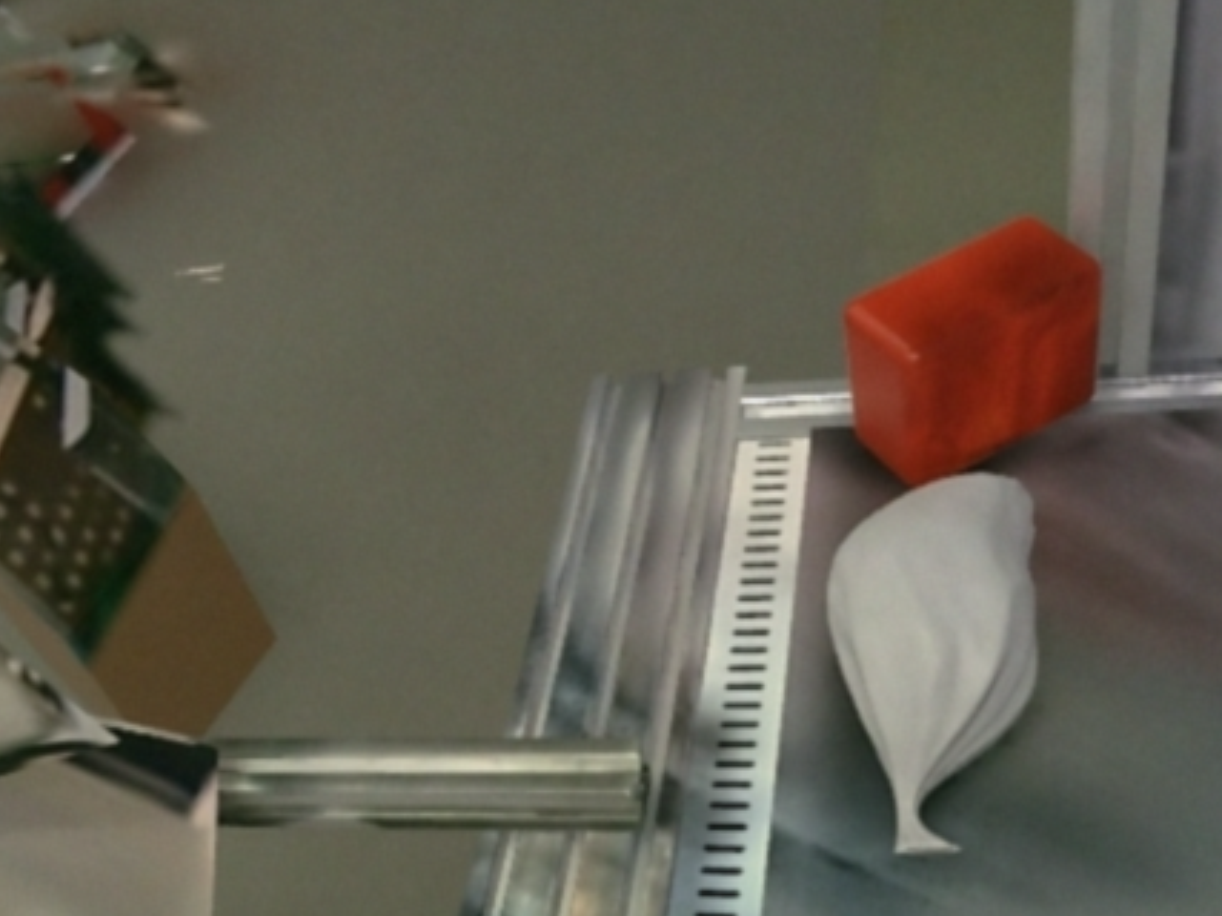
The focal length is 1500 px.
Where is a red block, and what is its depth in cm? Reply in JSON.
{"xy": [934, 353], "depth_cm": 68.0}
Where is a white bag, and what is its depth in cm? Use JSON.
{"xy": [905, 591], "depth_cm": 62.1}
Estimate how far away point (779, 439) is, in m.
0.80
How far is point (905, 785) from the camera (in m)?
0.62
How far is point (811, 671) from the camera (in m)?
0.68
